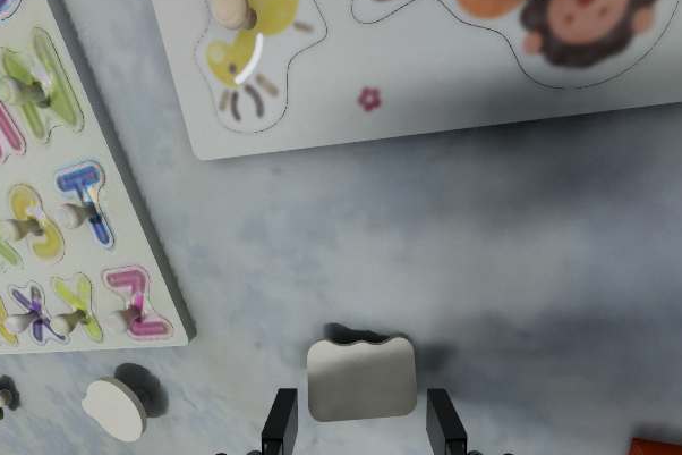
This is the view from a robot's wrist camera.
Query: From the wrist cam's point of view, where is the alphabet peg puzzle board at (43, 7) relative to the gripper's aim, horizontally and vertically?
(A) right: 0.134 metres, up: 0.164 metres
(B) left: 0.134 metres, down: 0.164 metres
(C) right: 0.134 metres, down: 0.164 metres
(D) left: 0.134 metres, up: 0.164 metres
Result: D
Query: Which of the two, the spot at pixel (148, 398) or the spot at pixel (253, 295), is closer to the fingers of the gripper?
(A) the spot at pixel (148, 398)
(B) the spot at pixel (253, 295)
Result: B
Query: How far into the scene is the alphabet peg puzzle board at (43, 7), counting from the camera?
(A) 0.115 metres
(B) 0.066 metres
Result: A
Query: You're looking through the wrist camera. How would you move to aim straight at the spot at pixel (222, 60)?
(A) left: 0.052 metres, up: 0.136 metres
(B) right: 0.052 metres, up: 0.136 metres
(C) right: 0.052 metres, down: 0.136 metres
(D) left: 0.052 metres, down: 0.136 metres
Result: A
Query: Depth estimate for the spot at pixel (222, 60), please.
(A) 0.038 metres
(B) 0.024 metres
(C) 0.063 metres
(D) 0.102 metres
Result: D
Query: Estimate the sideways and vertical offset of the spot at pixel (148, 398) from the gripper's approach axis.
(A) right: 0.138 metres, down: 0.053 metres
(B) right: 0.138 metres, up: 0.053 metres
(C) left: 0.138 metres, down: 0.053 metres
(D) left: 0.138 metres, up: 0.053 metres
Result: C
